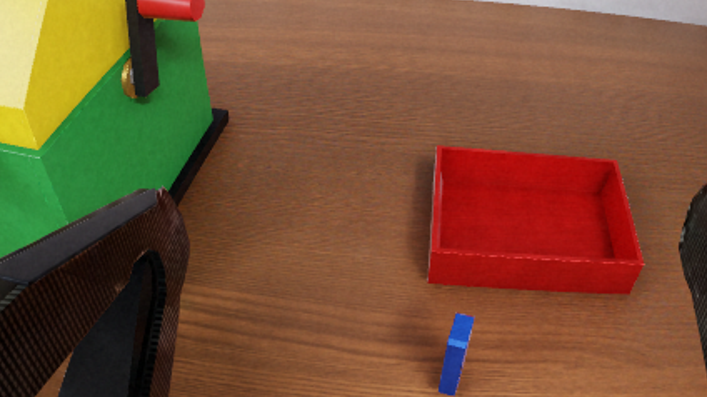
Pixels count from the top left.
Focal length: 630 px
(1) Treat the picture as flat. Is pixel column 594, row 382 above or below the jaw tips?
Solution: Below
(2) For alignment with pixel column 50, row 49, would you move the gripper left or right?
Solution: Left
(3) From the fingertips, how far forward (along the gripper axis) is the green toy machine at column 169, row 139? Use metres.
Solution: 0.235 metres
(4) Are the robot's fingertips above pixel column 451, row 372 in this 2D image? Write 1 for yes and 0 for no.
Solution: 1
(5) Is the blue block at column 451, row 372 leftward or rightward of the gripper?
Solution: Right
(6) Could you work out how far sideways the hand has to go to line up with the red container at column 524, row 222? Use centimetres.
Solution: Right 7.0 centimetres
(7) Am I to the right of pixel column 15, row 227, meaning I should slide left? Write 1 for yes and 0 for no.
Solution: 1
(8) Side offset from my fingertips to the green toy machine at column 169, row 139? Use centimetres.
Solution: Left 15.2 centimetres
